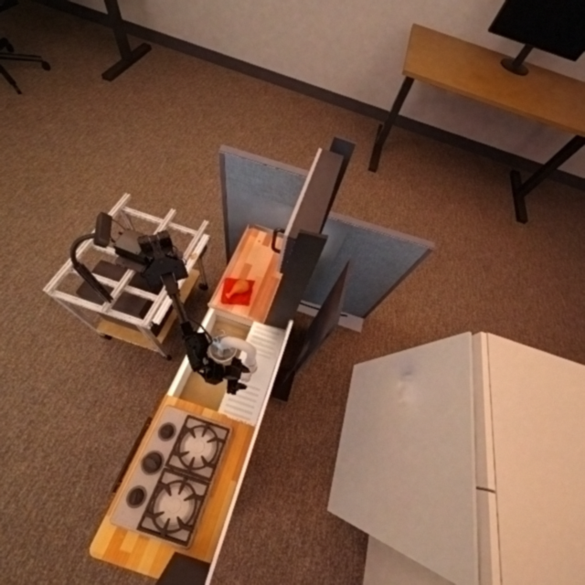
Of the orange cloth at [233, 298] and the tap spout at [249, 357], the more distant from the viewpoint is the orange cloth.
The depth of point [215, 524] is 0.745 metres.
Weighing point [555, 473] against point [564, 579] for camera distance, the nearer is point [564, 579].
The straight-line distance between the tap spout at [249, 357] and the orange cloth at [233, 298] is 0.306 metres.
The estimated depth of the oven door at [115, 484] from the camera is 0.791 metres.
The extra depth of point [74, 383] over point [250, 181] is 0.283 metres.
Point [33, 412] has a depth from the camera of 1.231 metres.
